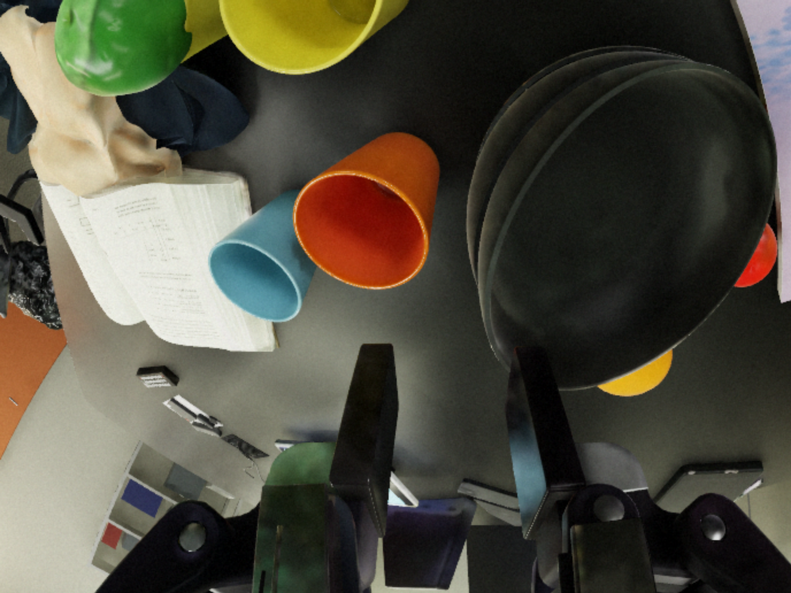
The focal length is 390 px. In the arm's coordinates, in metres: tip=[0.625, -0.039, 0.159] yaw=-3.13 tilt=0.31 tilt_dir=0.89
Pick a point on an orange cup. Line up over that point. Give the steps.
Orange cup: at (361, 210)
Spot straight below the gripper: (486, 228)
Offset right in the picture ≈ -0.091 m
Offset up in the picture ≈ -0.063 m (measured in the arm's xy plane; from this camera angle, the point appears above the landing spot)
Picture right, in the arm's axes = (cos(yaw), sin(yaw)) = (cos(-3.13), sin(-3.13)) = (-1.000, -0.012)
Picture up, in the arm's axes = (-sin(yaw), cos(yaw)) = (0.012, -1.000)
Move = offset right * picture right + offset up * picture up = -0.091 * (-1.000, -0.012) + (-0.063) * (0.012, -1.000) = (0.090, 0.064) m
New position = tip + move = (0.625, -0.039) + (0.090, 0.064) = (0.715, 0.025) m
Distance to move = sqrt(0.090^2 + 0.064^2) = 0.110 m
Lined up before moving (within 0.02 m)? 0.110 >= 0.02, so no
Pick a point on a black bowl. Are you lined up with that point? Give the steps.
Black bowl: at (506, 139)
Spot straight below the gripper: (486, 228)
Offset right in the picture ≈ 0.003 m
Offset up in the picture ≈ 0.026 m
Picture right, in the arm's axes = (cos(yaw), sin(yaw)) = (cos(-3.13), sin(-3.13)) = (-1.000, -0.012)
Picture up, in the arm's axes = (-sin(yaw), cos(yaw)) = (0.012, -1.000)
Move = offset right * picture right + offset up * picture up = 0.003 * (-1.000, -0.012) + 0.026 * (0.012, -1.000) = (-0.003, -0.026) m
New position = tip + move = (0.625, -0.039) + (-0.003, -0.026) = (0.622, -0.065) m
Distance to move = sqrt((-0.003)^2 + (-0.026)^2) = 0.026 m
Lined up (within 0.02 m)? 0.026 >= 0.02, so no
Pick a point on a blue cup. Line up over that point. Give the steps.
Blue cup: at (239, 261)
Spot straight below the gripper: (486, 228)
Offset right in the picture ≈ -0.190 m
Offset up in the picture ≈ -0.097 m
Picture right, in the arm's axes = (cos(yaw), sin(yaw)) = (cos(-3.13), sin(-3.13)) = (-1.000, -0.012)
Picture up, in the arm's axes = (-sin(yaw), cos(yaw)) = (0.012, -1.000)
Move = offset right * picture right + offset up * picture up = -0.190 * (-1.000, -0.012) + (-0.097) * (0.012, -1.000) = (0.189, 0.099) m
New position = tip + move = (0.625, -0.039) + (0.189, 0.099) = (0.814, 0.060) m
Distance to move = sqrt(0.189^2 + 0.099^2) = 0.213 m
Lined up before moving (within 0.02 m)? 0.213 >= 0.02, so no
